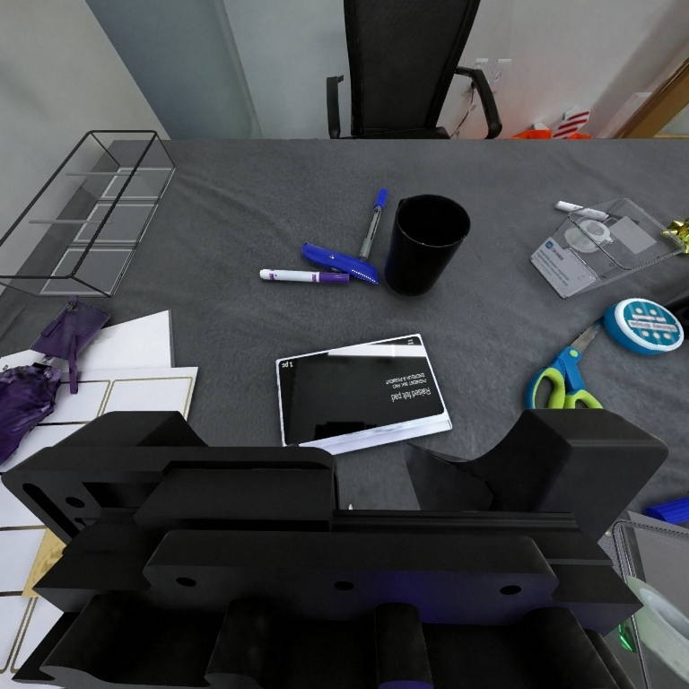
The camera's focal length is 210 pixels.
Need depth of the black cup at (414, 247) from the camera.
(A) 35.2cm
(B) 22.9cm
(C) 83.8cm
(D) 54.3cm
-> (B)
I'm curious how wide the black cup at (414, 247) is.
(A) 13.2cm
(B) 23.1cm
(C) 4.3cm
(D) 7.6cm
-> (D)
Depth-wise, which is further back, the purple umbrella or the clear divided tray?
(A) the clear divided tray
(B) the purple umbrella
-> (A)
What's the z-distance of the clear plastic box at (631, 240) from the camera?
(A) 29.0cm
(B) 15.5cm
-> (A)
